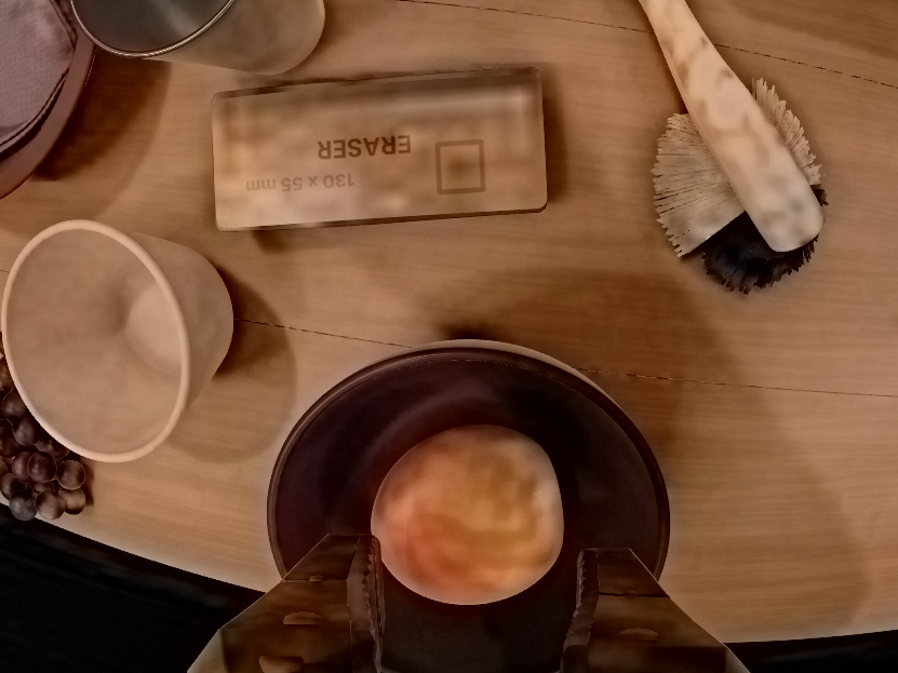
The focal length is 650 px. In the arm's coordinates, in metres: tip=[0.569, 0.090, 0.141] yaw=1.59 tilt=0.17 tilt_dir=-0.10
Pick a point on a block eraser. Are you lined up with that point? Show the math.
Block eraser: pixel (476, 118)
Going straight down, the gripper lands at: (485, 518)
Error right in the picture ~ -0.004 m
Error up in the picture ~ 0.134 m
Picture right, in the arm's axes = (cos(yaw), sin(yaw)) = (cos(1.59), sin(1.59)) = (-0.019, 1.000)
Picture up, in the arm's axes = (-sin(yaw), cos(yaw)) = (-1.000, -0.019)
Move = error right * picture right + error up * picture up = -0.004 * (-0.019, 1.000) + 0.134 * (-1.000, -0.019) = (-0.134, -0.007) m
New position = tip + move = (0.569, 0.090) + (-0.134, -0.007) = (0.435, 0.083) m
Length of the move = sqrt((-0.134)**2 + (-0.007)**2) = 0.134 m
Lined up (within 0.02 m)? 0.134 >= 0.02, so no
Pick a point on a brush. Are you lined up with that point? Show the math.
Brush: pixel (759, 230)
Going straight down, the gripper lands at: (485, 518)
Error right in the picture ~ 0.103 m
Error up in the picture ~ 0.093 m
Picture right, in the arm's axes = (cos(yaw), sin(yaw)) = (cos(1.59), sin(1.59)) = (-0.019, 1.000)
Picture up, in the arm's axes = (-sin(yaw), cos(yaw)) = (-1.000, -0.019)
Move = error right * picture right + error up * picture up = 0.103 * (-0.019, 1.000) + 0.093 * (-1.000, -0.019) = (-0.095, 0.101) m
New position = tip + move = (0.569, 0.090) + (-0.095, 0.101) = (0.474, 0.191) m
Length of the move = sqrt((-0.095)**2 + 0.101**2) = 0.139 m
Lined up (within 0.02 m)? 0.139 >= 0.02, so no
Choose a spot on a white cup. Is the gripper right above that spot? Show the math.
White cup: pixel (97, 336)
Going straight down, the gripper lands at: (485, 518)
Error right in the picture ~ -0.181 m
Error up in the picture ~ 0.044 m
Picture right, in the arm's axes = (cos(yaw), sin(yaw)) = (cos(1.59), sin(1.59)) = (-0.019, 1.000)
Picture up, in the arm's axes = (-sin(yaw), cos(yaw)) = (-1.000, -0.019)
Move = error right * picture right + error up * picture up = -0.181 * (-0.019, 1.000) + 0.044 * (-1.000, -0.019) = (-0.041, -0.182) m
New position = tip + move = (0.569, 0.090) + (-0.041, -0.182) = (0.528, -0.092) m
Length of the move = sqrt((-0.041)**2 + (-0.182)**2) = 0.187 m
Lined up (within 0.02 m)? 0.187 >= 0.02, so no
